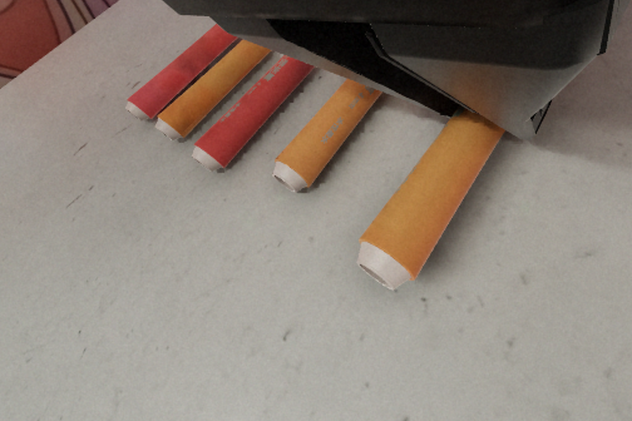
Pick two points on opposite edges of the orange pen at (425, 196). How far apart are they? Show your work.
True size: about 1.5 cm
Edge pixels: (402, 182), (453, 213)
Size in pixels = sqrt((453 - 402)^2 + (213 - 182)^2) = 60 px
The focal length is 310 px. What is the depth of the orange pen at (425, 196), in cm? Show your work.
Distance = focal length * true size / size in pixels = 310 * 1.5 / 60 = 7.8 cm
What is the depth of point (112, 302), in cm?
12.4
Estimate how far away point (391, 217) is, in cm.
7.4
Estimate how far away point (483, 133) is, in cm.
8.3
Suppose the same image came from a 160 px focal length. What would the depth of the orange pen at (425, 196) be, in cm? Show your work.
Distance = focal length * true size / size in pixels = 160 * 1.5 / 60 = 4.0 cm
